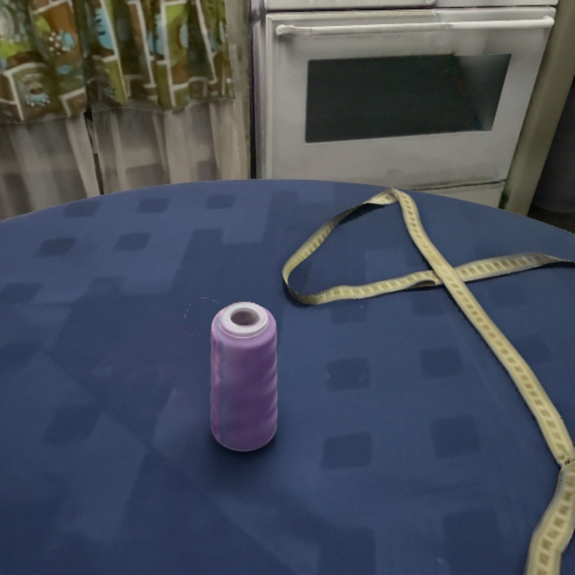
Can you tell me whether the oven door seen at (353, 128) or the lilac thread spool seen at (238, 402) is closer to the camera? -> lilac thread spool
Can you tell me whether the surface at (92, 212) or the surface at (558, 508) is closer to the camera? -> surface at (558, 508)
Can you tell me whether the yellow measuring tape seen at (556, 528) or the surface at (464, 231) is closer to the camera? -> yellow measuring tape seen at (556, 528)
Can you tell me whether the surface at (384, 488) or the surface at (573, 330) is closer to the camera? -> surface at (384, 488)
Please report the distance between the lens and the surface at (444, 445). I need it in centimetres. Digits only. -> 39.2
